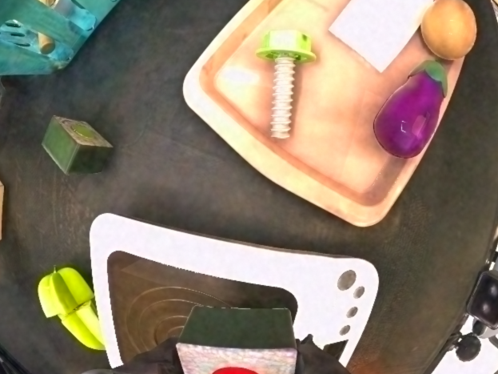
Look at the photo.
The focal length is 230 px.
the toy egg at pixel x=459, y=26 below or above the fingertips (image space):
above
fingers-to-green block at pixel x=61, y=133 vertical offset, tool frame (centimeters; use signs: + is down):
-9.0
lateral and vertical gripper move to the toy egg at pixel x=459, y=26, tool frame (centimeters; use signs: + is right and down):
[+13.5, -16.1]
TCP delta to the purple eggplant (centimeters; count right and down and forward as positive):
[+8.9, -10.4, +3.6]
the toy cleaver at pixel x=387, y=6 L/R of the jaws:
right
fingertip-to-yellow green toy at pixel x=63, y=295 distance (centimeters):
14.2
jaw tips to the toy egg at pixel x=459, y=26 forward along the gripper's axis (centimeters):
2.6
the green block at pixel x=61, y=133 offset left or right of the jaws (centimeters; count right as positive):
-11.5
